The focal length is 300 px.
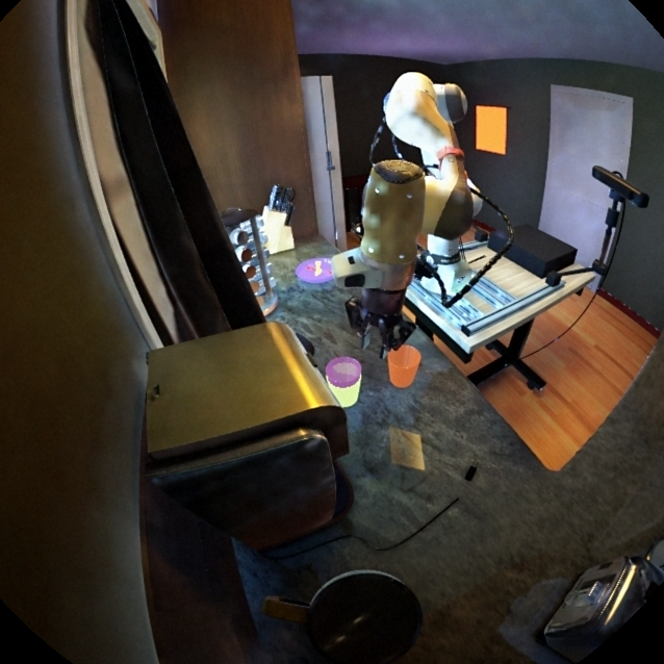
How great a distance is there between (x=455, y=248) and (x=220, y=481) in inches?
37.17

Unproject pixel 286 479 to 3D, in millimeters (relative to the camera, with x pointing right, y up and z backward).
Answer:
(-48, -161, -297)

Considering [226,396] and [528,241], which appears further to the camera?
[528,241]

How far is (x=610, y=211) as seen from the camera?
0.373 m

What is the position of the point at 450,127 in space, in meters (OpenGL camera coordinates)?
(0.228, 0.381, -0.442)

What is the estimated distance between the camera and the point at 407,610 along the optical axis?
22.5cm

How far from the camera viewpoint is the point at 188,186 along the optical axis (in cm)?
44.8

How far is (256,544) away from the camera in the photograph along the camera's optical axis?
1.314 feet

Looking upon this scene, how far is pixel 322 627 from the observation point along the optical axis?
21.5 centimetres

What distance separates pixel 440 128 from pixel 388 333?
0.400 metres

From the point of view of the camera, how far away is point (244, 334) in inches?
14.21

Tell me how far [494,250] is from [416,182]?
4.005 ft

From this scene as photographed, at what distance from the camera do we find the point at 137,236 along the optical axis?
0.348 meters

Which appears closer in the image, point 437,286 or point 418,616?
point 418,616

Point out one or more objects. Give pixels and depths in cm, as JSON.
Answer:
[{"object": "orange cup", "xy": [406, 361], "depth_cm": 72.9}, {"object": "dark window curtain", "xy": [166, 234], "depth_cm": 43.8}, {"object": "purple cup", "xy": [350, 371], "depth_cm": 68.6}]

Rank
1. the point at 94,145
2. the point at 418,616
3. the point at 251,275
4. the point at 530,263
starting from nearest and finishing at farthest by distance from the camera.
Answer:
the point at 418,616, the point at 94,145, the point at 251,275, the point at 530,263

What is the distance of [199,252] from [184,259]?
0.203ft

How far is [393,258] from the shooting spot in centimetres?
40.2
